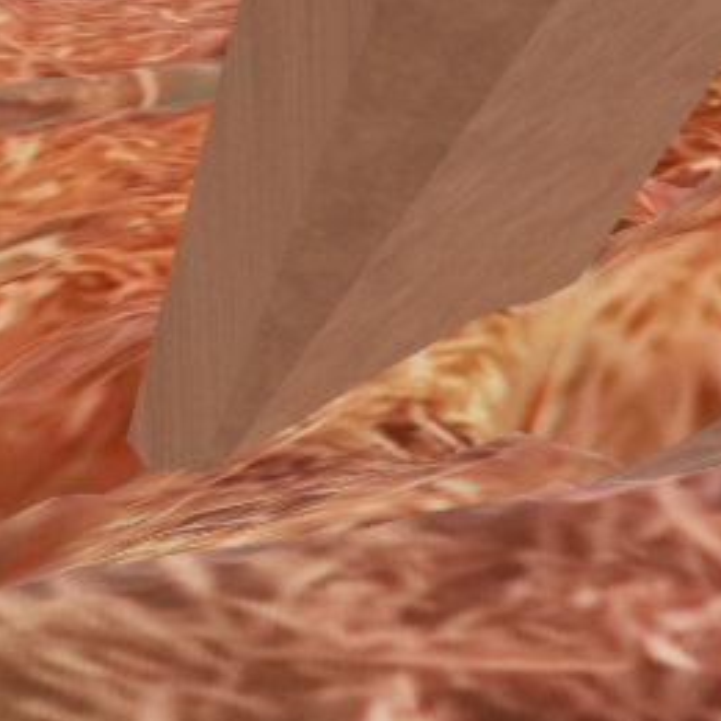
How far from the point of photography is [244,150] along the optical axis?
129.9 cm

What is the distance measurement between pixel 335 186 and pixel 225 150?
0.217 ft

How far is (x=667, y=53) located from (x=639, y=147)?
60 mm

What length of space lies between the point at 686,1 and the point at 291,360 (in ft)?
0.435

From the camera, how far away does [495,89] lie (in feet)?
3.989

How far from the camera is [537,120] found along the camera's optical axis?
1255 millimetres

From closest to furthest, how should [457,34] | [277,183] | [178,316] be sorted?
[457,34]
[277,183]
[178,316]

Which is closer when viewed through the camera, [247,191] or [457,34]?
[457,34]

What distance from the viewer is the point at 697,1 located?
1.245m

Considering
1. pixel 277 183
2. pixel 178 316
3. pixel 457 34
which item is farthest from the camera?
pixel 178 316

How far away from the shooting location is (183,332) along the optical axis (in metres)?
1.368

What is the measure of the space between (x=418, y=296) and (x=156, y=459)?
10.3 cm

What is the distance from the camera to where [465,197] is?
127.7 cm

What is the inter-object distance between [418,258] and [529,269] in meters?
0.071

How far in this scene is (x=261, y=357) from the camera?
4.328ft

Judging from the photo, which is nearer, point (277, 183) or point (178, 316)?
point (277, 183)

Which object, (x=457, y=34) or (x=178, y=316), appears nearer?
(x=457, y=34)

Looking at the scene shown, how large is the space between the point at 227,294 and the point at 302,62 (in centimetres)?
9.3

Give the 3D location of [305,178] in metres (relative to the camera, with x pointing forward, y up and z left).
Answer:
(1.256, 0.037, 0.011)

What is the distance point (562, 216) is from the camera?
4.401 feet

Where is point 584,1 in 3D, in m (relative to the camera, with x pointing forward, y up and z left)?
(1.196, 0.069, -0.043)

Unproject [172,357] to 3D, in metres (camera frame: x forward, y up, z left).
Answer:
(1.381, 0.001, 0.042)

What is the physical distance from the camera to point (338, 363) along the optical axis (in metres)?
1.342
